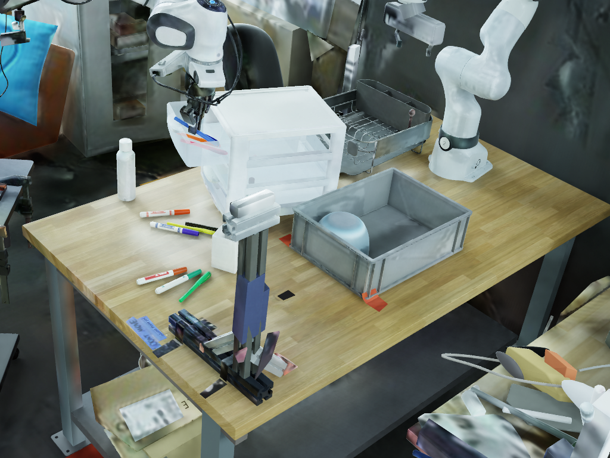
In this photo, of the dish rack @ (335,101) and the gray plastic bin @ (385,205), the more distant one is the dish rack.
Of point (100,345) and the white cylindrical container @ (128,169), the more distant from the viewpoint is point (100,345).
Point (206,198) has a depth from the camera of 8 ft.
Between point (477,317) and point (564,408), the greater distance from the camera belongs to point (477,317).
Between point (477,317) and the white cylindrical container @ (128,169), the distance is 5 ft.
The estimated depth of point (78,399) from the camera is 8 ft.
